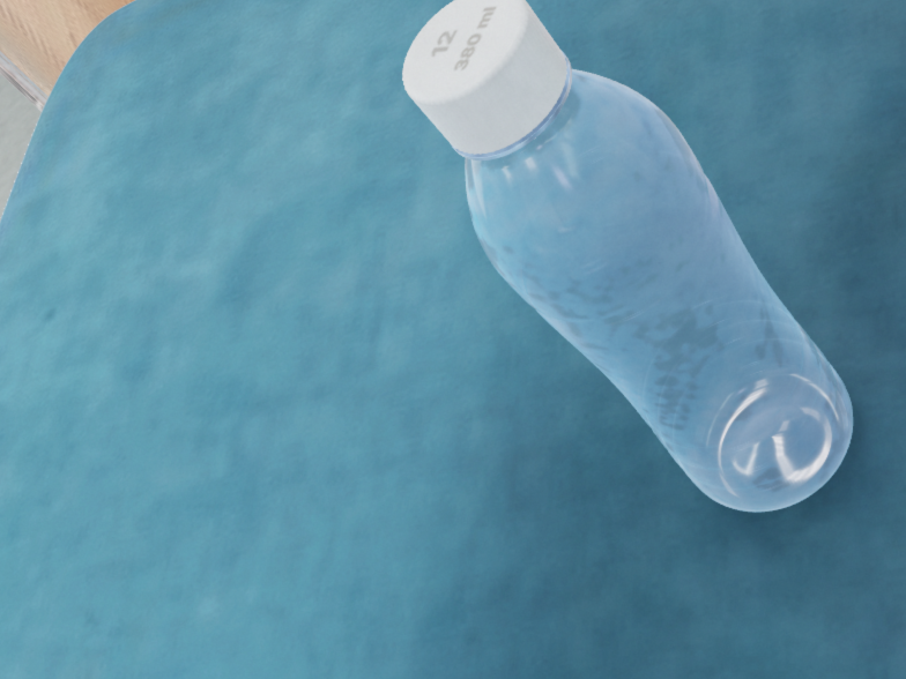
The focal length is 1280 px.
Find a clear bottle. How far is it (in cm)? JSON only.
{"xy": [556, 210], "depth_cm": 28.4}
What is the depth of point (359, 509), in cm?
49.1
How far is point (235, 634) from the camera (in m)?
0.49
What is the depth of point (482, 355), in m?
0.50
